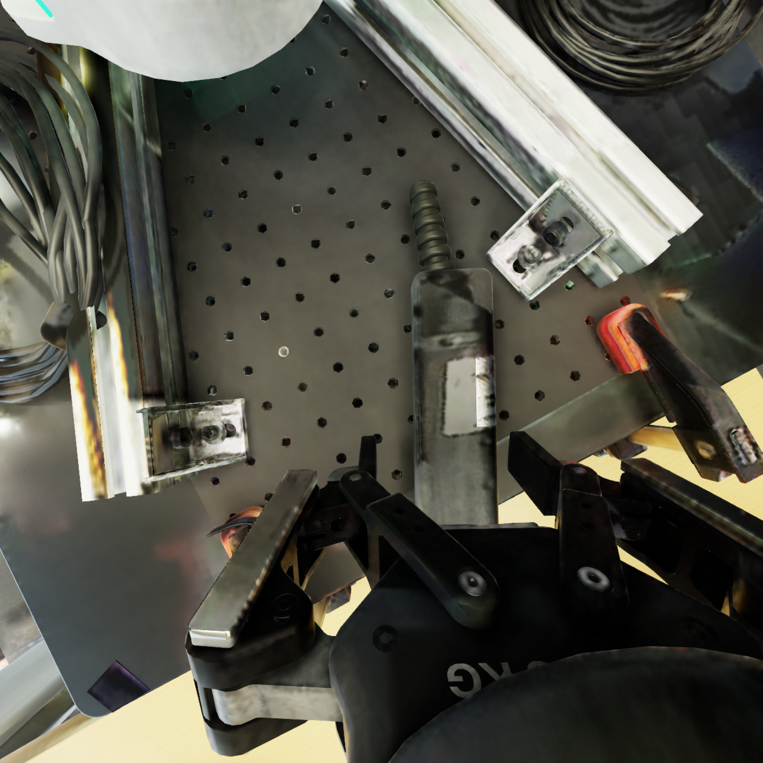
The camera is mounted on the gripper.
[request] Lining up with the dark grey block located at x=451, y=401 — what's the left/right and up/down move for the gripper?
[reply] Right: 0.7 cm, then up: 2.3 cm
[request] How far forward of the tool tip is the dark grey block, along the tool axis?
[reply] Roughly 0.7 cm
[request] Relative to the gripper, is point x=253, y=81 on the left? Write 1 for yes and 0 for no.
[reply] 1
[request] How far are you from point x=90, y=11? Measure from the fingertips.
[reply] Roughly 24.9 cm
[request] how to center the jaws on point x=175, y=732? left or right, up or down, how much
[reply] Left: 22.1 cm, then down: 31.4 cm
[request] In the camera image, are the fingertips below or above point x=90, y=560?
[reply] Above
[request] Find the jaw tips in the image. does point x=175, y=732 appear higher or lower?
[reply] Lower
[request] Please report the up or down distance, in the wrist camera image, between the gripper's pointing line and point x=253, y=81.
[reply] Up: 21.3 cm
